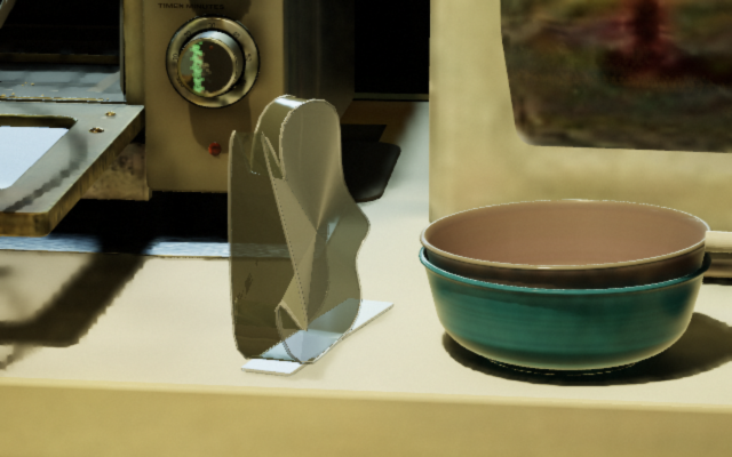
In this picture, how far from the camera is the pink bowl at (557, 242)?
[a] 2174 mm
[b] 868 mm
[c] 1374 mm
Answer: b
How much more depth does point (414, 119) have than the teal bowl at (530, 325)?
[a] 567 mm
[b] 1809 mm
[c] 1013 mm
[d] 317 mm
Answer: a
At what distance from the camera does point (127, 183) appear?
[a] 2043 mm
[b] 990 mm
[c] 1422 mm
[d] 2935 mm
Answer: b
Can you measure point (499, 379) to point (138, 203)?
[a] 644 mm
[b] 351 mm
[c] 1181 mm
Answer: b
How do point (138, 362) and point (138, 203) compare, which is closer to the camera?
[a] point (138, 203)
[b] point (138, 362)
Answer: b
